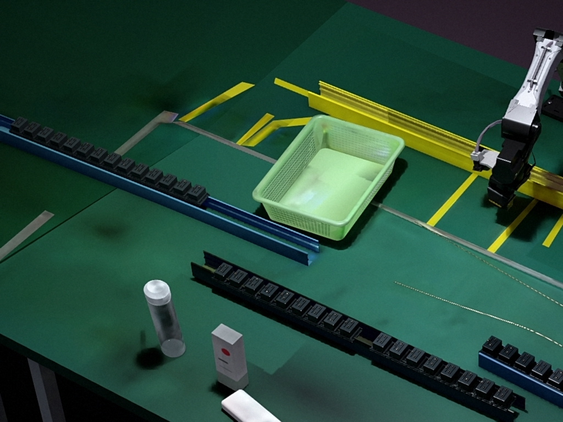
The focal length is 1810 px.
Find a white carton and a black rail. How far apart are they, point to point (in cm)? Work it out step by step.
White carton: pixel (232, 372), depth ≈ 400.0 cm
Black rail: pixel (309, 309), depth ≈ 414.2 cm
Offset across the image ≈ 21.8 cm
Depth offset = 414.2 - 400.0 = 14.2 cm
Straight-line distance = √(offset across the image² + depth offset²) = √(21.8² + 14.2²) = 26.0 cm
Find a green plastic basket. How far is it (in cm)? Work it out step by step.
Location: (325, 168)
Edge pixels: (289, 144), (369, 202)
Apparent span = √((369 - 289)² + (202 - 144)²) = 99 px
True span ≈ 25.5 cm
Depth = focal length × true span / apparent span = 1810 × 25.5 / 99 = 466.2 cm
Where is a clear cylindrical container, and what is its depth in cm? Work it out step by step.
Location: (158, 310)
Edge pixels: (153, 321), (176, 315)
Apparent span = √((176 - 153)² + (321 - 315)²) = 24 px
True span ≈ 5.5 cm
Depth = focal length × true span / apparent span = 1810 × 5.5 / 24 = 414.8 cm
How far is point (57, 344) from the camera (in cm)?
418.5
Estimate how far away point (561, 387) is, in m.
3.915
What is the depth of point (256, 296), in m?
4.194
